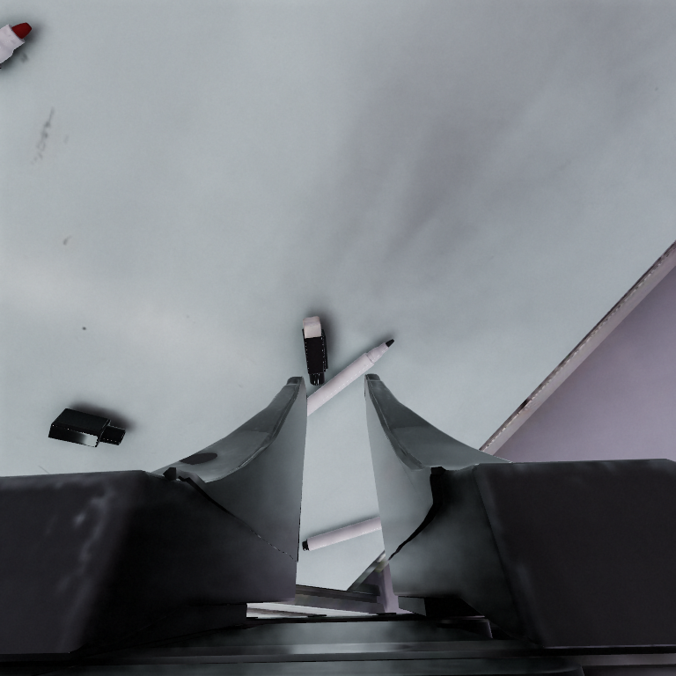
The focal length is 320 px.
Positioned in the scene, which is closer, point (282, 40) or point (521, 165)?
point (282, 40)

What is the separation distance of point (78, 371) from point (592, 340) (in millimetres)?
371

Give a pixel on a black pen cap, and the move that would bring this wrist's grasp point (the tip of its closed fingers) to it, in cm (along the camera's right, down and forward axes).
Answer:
(310,334), offset (-1.4, -1.6, 3.1)

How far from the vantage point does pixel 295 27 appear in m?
0.12

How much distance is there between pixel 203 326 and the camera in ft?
0.57

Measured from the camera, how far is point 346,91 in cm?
13.6

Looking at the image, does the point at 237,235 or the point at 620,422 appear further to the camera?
the point at 620,422

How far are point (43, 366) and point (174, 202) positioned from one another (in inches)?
4.51

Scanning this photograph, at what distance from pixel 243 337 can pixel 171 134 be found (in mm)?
98

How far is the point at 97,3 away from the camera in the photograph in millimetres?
113

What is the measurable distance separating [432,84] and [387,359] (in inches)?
5.55

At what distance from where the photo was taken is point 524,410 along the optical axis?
295 mm

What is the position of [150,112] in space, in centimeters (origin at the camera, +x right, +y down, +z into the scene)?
(-7.6, -9.1, 12.9)

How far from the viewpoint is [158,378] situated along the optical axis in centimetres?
18.2

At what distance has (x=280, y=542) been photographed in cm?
8.7

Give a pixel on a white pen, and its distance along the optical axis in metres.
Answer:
(337,537), 0.266 metres

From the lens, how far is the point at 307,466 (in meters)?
0.23

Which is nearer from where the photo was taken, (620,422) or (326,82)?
(326,82)

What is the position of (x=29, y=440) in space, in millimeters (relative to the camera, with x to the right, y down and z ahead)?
(-181, 60, 186)
